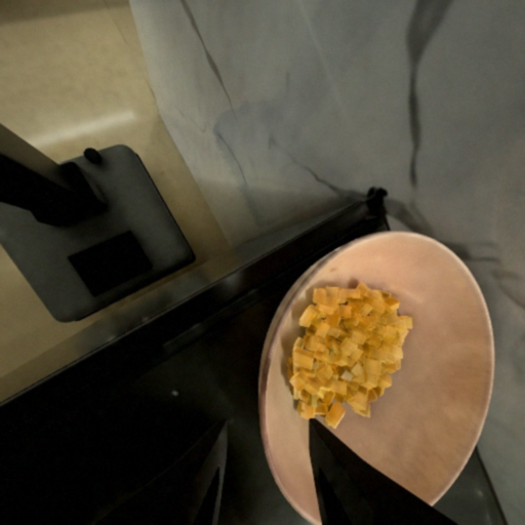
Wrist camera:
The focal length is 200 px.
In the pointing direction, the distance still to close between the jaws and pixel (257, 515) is 2.6 inches.
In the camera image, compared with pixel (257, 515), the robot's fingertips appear higher.
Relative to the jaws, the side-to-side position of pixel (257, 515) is 0.2 inches left.
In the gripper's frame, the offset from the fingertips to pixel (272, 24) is 0.3 inches right, 11.6 inches up and 4.1 inches forward.
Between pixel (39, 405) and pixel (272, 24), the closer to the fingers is pixel (39, 405).
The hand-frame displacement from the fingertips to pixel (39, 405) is 5.5 inches left, 0.6 inches down and 1.5 inches forward.
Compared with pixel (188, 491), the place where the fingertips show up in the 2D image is higher.
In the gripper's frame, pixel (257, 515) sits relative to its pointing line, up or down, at 4.7 inches down.
